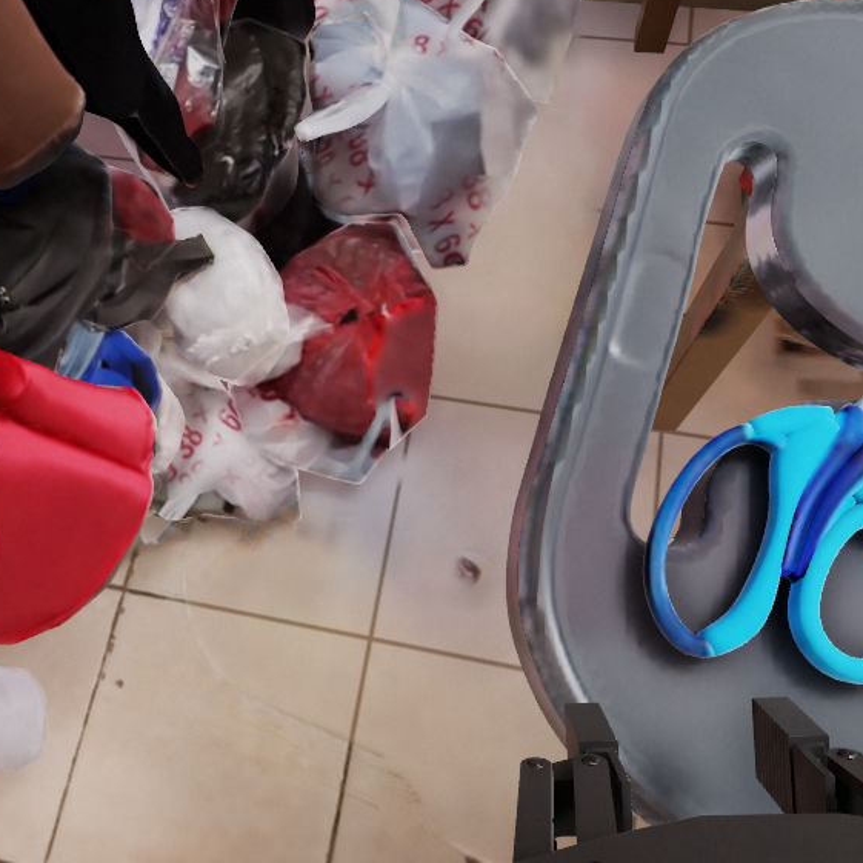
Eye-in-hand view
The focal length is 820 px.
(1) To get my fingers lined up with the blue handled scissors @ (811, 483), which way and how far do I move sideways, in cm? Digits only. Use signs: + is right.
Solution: 4.7
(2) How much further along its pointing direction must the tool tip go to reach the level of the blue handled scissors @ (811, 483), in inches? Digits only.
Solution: 1.7
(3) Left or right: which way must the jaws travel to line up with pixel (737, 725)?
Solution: right
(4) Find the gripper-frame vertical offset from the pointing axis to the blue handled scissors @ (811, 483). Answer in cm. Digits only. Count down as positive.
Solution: -5.3
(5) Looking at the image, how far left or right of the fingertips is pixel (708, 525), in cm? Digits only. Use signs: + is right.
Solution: 2.3
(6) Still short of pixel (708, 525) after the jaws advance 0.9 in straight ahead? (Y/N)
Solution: Y.
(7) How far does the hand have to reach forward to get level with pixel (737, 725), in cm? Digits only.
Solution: 3.0
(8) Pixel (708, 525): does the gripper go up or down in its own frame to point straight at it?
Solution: up
